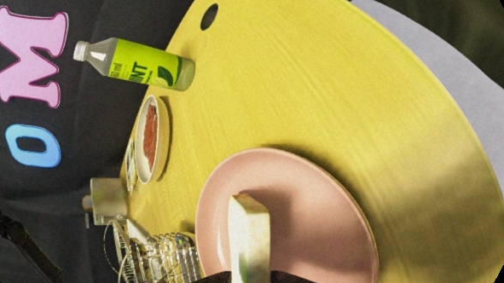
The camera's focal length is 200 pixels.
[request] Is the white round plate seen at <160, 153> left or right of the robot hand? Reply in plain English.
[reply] It's left for the white round plate seen at <160, 153>.
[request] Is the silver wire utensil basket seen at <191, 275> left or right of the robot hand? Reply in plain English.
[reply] It's left for the silver wire utensil basket.
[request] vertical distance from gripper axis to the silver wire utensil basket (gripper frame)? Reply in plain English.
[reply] Shift 106 millimetres down to line up.
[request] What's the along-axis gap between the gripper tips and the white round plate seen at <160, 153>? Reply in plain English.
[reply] Around 210 millimetres forward.
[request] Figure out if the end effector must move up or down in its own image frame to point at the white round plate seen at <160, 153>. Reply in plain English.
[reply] Up, in its own frame.
